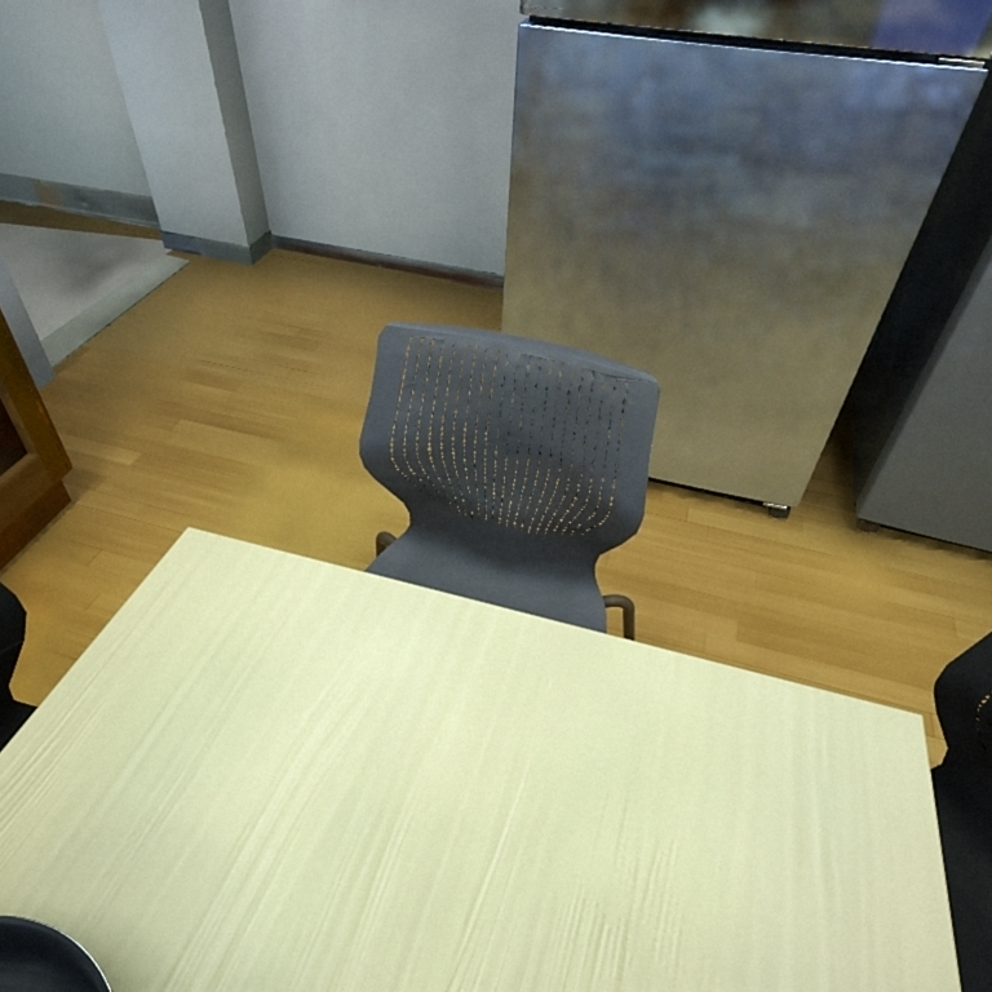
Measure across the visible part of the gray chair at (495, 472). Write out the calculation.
Actual span ≈ 45.4 cm
Edge pixels: (359, 448), (645, 500)
Span in pixels = √((645 − 359)² + (500 − 448)²) = 291 px
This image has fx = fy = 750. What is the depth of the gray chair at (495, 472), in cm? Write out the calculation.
Depth = focal length × actual span / span in pixels = 750 × 45.4 / 291 = 117.0 cm
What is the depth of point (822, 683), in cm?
163.1
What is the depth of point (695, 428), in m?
1.865
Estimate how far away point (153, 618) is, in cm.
88.5
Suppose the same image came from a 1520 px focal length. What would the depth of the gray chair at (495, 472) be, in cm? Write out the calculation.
Depth = focal length × actual span / span in pixels = 1520 × 45.4 / 291 = 237.1 cm
